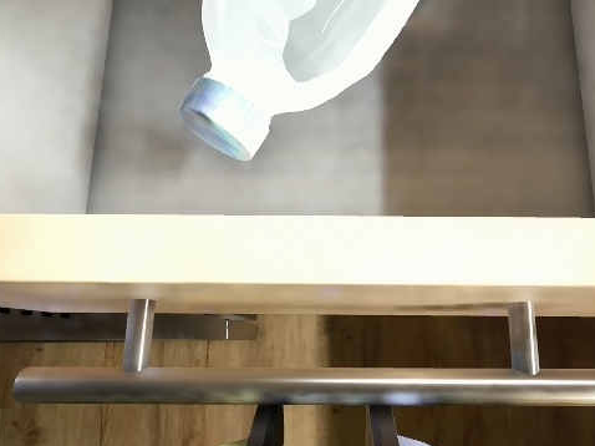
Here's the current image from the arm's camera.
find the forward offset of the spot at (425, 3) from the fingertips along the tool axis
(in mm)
~102 mm
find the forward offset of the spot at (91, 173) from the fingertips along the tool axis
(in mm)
~64 mm
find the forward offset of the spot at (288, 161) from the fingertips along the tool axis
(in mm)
~66 mm
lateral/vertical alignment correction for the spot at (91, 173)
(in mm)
left: 112 mm; up: 85 mm
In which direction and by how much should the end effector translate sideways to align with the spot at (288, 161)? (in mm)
left: 19 mm
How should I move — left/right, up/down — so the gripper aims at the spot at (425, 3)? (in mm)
right: 50 mm; up: 170 mm
